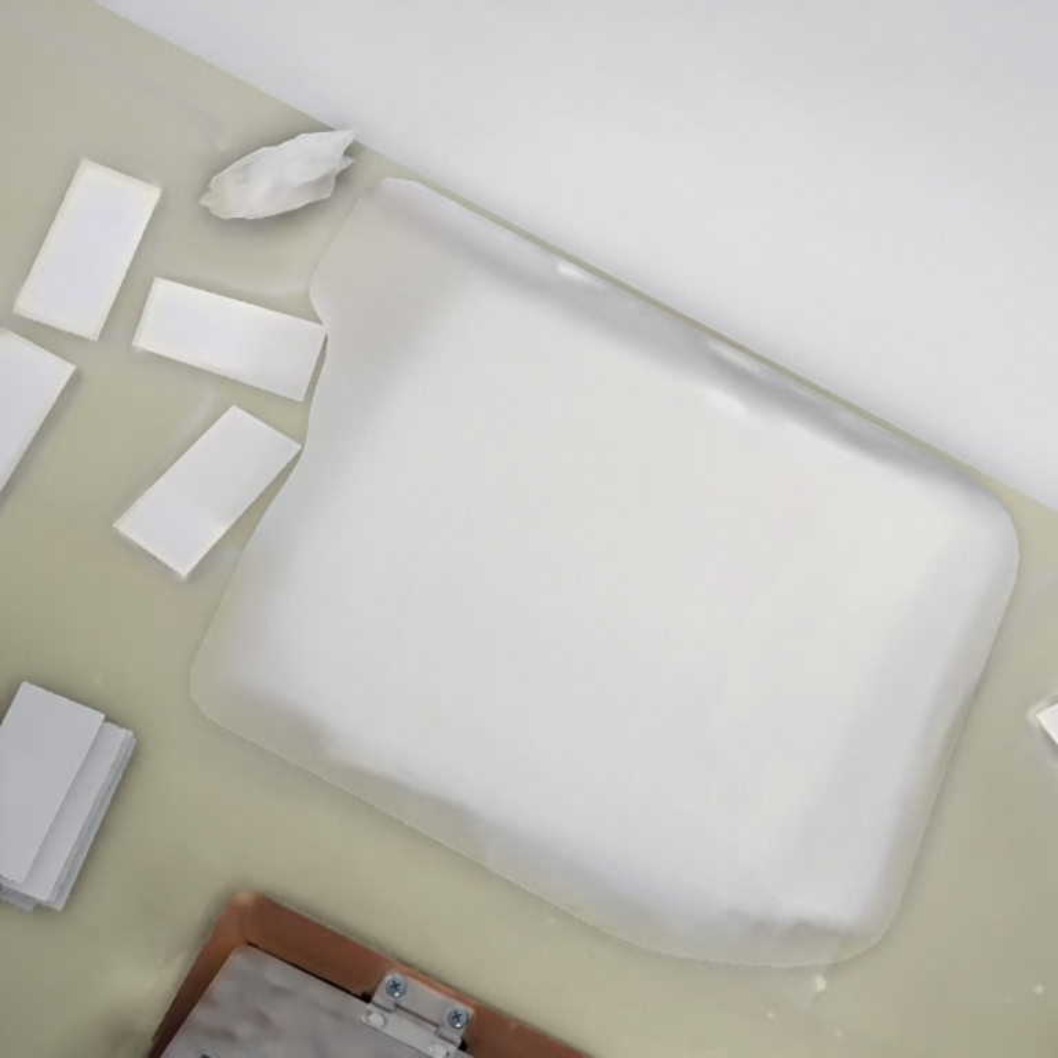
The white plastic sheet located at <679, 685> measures 0.3m across.
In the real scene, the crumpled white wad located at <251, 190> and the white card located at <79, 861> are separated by 0.3m, point to point.
